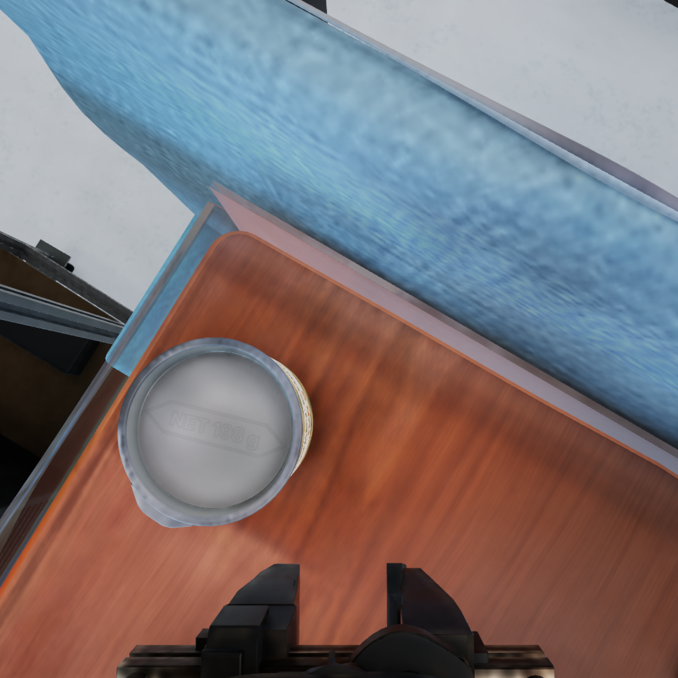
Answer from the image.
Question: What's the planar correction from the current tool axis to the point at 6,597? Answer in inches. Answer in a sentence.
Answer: The gripper should go 5.9 inches to the left and 0.8 inches down.

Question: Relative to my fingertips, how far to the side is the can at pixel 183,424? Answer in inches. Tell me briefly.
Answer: For the can at pixel 183,424: 2.4 inches to the left.

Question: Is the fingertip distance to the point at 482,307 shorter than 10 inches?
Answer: yes

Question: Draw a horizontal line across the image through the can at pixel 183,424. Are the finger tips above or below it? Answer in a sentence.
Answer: In the image, the finger tips are below the can at pixel 183,424.

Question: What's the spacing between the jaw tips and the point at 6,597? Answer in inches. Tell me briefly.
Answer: 6.5 inches, roughly.

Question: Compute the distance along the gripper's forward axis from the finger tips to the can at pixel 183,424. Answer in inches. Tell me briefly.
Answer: About 0.8 inches, forward only.

